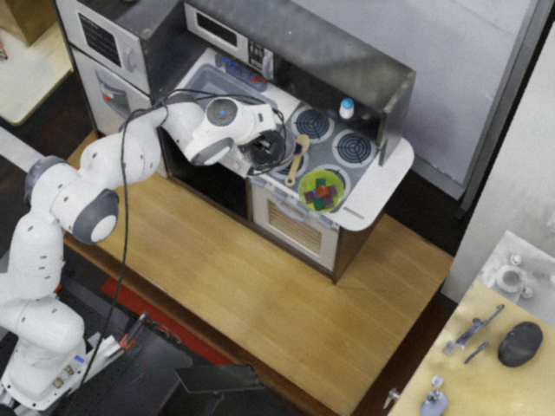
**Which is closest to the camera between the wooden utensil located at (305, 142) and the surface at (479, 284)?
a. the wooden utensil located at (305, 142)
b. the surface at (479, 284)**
b

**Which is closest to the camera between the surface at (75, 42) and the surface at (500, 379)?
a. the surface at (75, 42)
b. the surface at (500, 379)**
b

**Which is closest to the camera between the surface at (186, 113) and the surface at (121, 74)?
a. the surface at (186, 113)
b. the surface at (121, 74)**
a

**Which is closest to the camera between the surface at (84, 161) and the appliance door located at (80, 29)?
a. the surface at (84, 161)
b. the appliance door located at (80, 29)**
a

